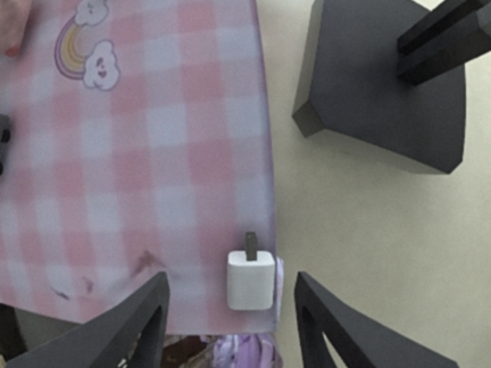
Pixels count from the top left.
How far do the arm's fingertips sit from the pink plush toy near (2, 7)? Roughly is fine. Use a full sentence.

The pink plush toy near (2, 7) lies roughly 10 inches from the fingertips.

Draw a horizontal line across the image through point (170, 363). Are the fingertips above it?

Yes.

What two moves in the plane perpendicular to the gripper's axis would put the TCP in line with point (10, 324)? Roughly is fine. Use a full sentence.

To center point (10, 324) on the tool axis, the gripper moves 10 inches to the left and 6 inches down.

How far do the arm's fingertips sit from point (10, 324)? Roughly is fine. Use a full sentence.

Point (10, 324) lies roughly 11 inches from the fingertips.

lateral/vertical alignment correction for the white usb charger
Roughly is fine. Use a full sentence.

In the plane perpendicular to the gripper's axis, the tool must move to align with the white usb charger by 0 inches to the right and 1 inch down.

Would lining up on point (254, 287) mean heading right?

yes

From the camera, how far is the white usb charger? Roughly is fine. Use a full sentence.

The camera is separated from the white usb charger by 5 inches.

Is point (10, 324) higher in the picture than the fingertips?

No.

